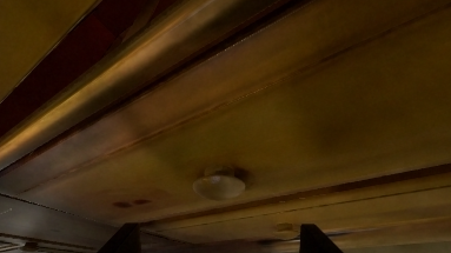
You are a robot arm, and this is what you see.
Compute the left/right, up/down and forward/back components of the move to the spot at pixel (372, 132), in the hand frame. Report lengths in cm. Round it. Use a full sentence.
To bring the fingertips to the spot at pixel (372, 132), the gripper must move 10cm right, 6cm up and 2cm forward.

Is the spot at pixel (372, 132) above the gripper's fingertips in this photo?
Yes.

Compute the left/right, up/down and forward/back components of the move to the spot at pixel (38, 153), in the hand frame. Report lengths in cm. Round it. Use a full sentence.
To bring the fingertips to the spot at pixel (38, 153), the gripper must move 16cm left, 4cm up and 6cm forward.

